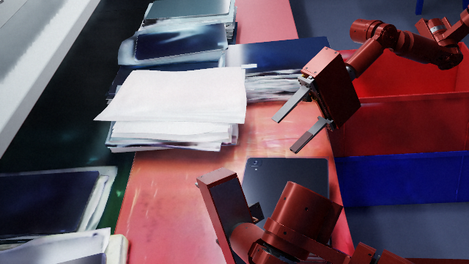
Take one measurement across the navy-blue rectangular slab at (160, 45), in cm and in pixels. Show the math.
Physical size ≈ 31.4 cm
Endpoints: (118, 49), (227, 39)
Size in the image = √((227 − 118)² + (49 − 39)²) = 109 px
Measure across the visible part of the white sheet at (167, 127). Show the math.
Physical size ≈ 22.2 cm
Endpoints: (118, 127), (218, 127)
Size in the image = 218 − 118 = 100 px
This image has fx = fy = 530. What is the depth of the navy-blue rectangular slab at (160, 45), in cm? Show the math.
Depth = focal length × physical size / size in the image = 530 × 31.4 / 109 = 152.7 cm
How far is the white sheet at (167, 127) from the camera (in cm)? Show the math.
Depth = focal length × physical size / size in the image = 530 × 22.2 / 100 = 117.7 cm
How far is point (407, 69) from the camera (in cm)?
221.2
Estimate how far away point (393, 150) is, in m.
1.966
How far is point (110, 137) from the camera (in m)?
1.189
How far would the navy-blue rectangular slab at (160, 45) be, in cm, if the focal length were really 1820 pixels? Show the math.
Depth = focal length × physical size / size in the image = 1820 × 31.4 / 109 = 524.3 cm
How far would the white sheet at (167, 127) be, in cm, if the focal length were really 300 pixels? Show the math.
Depth = focal length × physical size / size in the image = 300 × 22.2 / 100 = 66.6 cm
